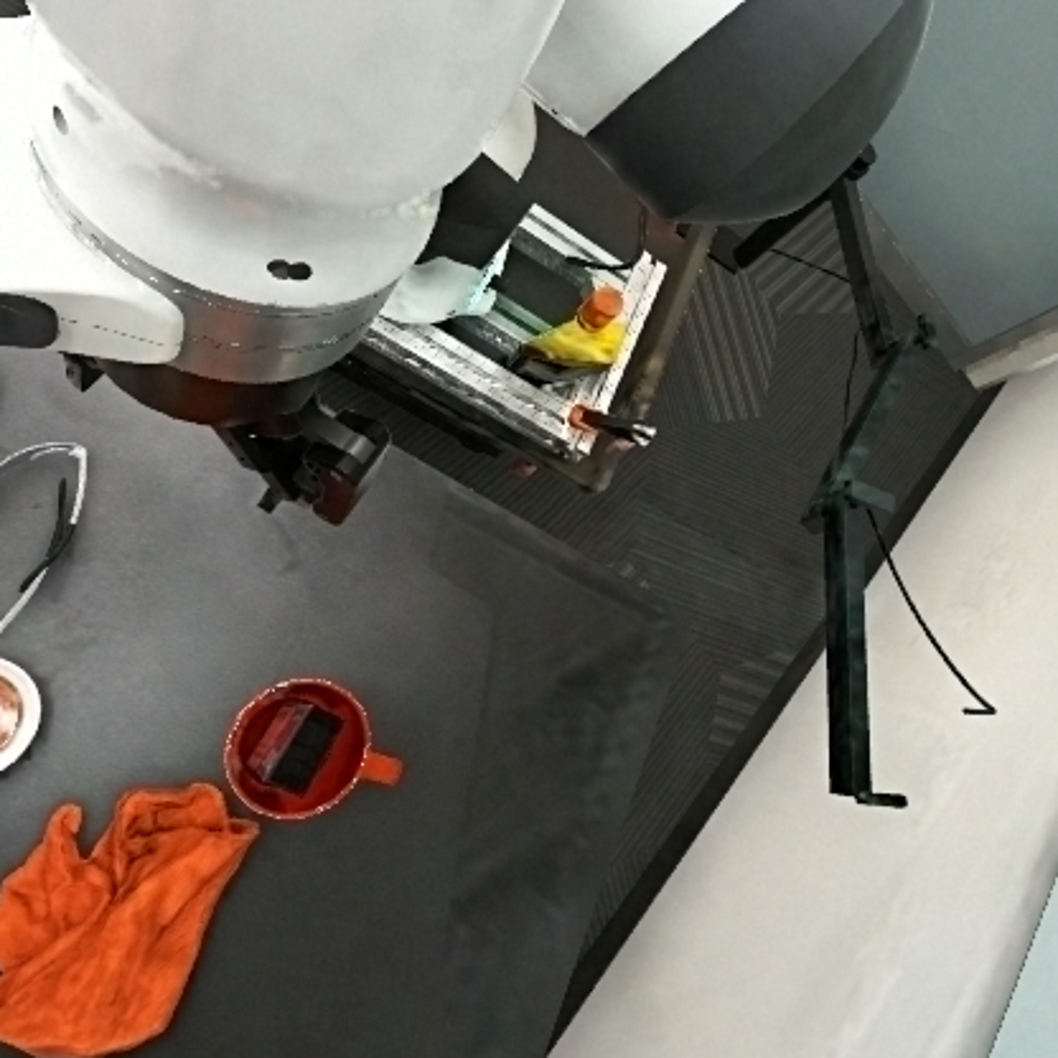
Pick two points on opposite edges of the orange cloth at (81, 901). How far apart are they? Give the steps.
Real span ~ 13.3 cm
Edges: (15, 870), (197, 956)
Apparent span = sqrt((197 - 15)**2 + (956 - 870)**2) = 201 px
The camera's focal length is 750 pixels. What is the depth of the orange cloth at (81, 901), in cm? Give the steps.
Distance = focal length * real span / apparent span = 750 * 13.3 / 201 = 49.6 cm
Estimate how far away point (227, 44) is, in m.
0.108
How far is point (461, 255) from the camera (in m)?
0.270
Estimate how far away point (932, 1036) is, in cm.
88.7
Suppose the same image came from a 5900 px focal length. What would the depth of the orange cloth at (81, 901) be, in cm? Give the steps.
Distance = focal length * real span / apparent span = 5900 * 13.3 / 201 = 390.4 cm
